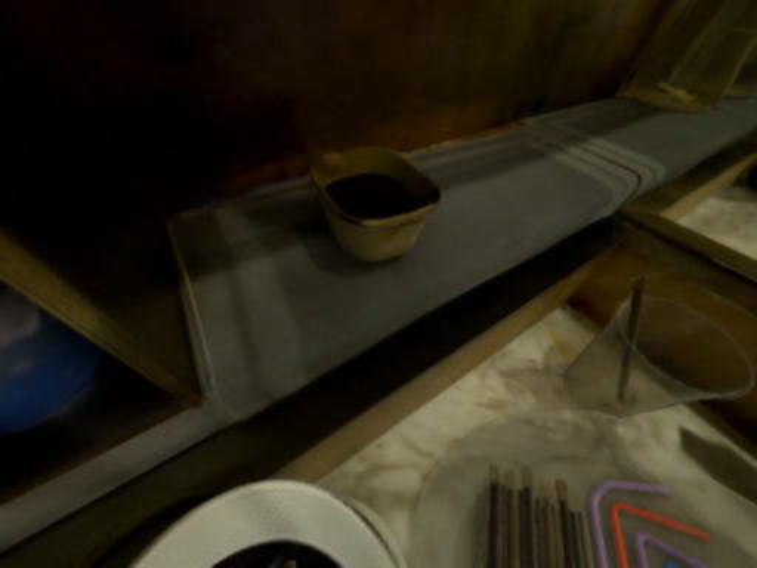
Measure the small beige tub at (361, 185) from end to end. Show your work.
True span ≈ 7.7 cm
Edge pixels: (327, 218), (429, 177)
Span in pixels = sqrt((429 - 327)^2 + (218 - 177)^2) = 110 px
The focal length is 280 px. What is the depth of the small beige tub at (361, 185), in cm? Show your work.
Depth = focal length * true span / span in pixels = 280 * 7.7 / 110 = 19.6 cm
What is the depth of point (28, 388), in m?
0.117
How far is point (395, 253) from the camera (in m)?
0.199
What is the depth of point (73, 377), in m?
0.131
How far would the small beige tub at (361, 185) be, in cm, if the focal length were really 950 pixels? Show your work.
Depth = focal length * true span / span in pixels = 950 * 7.7 / 110 = 66.5 cm
